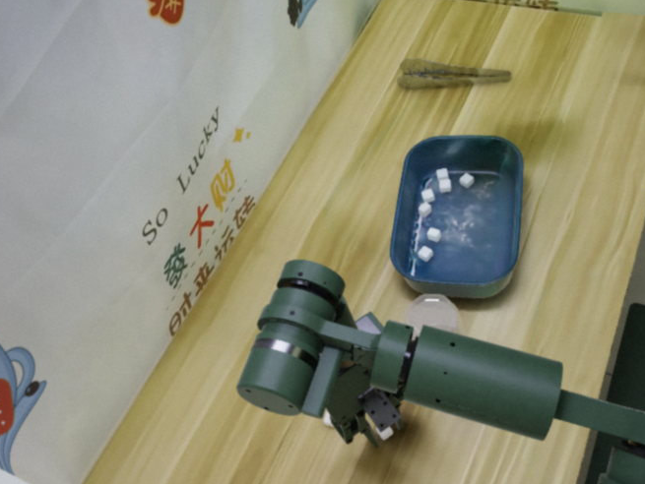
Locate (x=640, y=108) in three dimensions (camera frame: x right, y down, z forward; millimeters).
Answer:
(469, -197, 1105)

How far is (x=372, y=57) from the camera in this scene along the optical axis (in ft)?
4.28

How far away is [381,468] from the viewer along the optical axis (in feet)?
2.95

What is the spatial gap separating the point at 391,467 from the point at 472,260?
1.005 ft

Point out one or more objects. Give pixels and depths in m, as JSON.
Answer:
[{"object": "blue plastic tray", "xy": [494, 167], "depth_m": 1.099}]

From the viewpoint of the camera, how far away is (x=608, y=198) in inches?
40.71

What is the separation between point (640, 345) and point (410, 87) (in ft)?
2.03

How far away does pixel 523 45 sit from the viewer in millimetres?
1233

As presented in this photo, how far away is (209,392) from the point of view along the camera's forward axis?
3.335ft

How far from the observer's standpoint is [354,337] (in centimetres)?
58.3

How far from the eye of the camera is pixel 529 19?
4.148 feet

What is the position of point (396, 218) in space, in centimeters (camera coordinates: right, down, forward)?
(10.1, -3.2, 102.3)

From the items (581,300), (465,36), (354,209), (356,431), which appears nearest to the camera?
(356,431)

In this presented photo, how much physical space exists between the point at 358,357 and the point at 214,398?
0.46 metres

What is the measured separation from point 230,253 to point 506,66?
539mm

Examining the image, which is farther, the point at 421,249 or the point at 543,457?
the point at 421,249

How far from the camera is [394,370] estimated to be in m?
0.57

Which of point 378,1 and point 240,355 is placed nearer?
point 240,355
